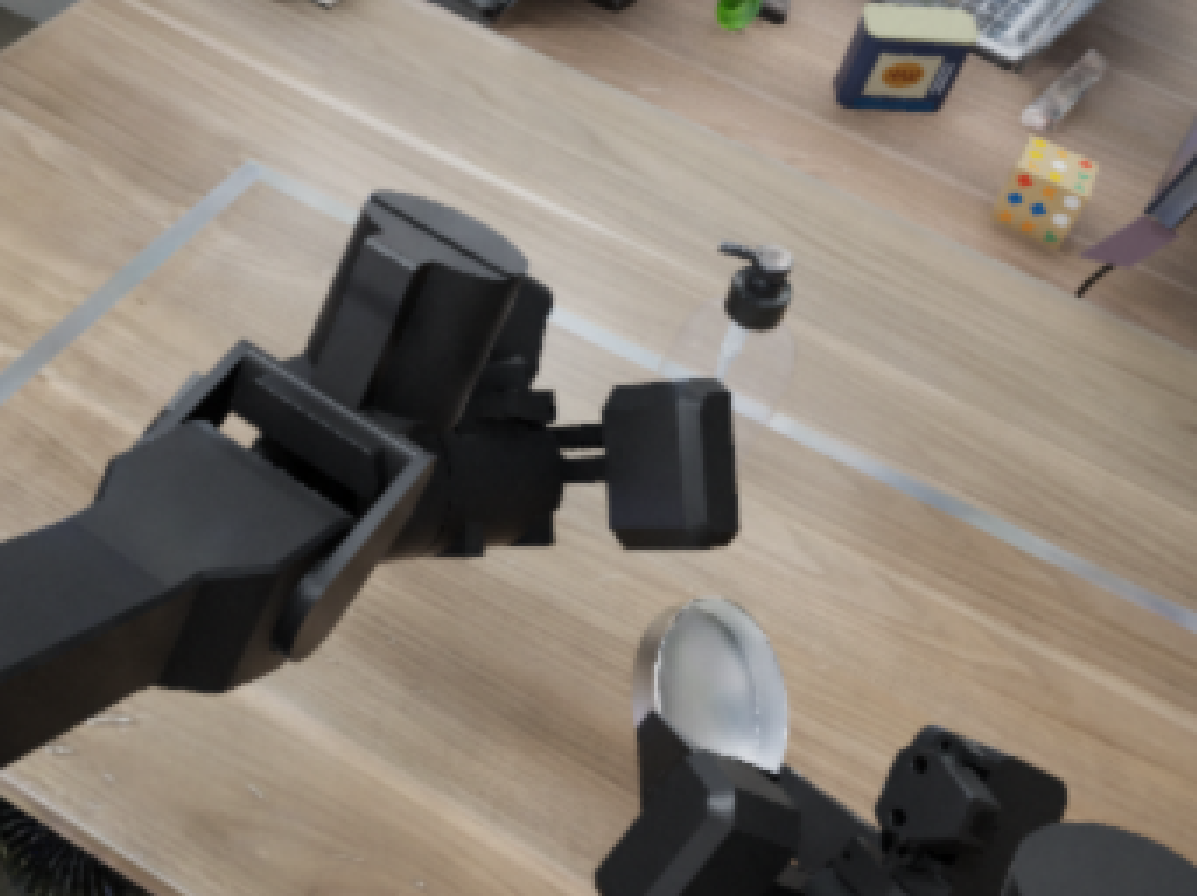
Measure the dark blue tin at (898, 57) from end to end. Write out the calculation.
Real span ~ 10.2 cm
Opposite edges: (844, 54), (962, 62)
Span in the image = sqrt((962 - 844)**2 + (62 - 54)**2) = 118 px
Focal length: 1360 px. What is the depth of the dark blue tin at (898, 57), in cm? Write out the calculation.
Distance = focal length * real span / span in the image = 1360 * 10.2 / 118 = 117.6 cm
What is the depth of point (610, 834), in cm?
68.9
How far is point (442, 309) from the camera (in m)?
0.420
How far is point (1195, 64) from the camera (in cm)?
136.3
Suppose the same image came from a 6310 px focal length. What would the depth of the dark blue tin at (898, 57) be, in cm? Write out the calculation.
Distance = focal length * real span / span in the image = 6310 * 10.2 / 118 = 545.4 cm
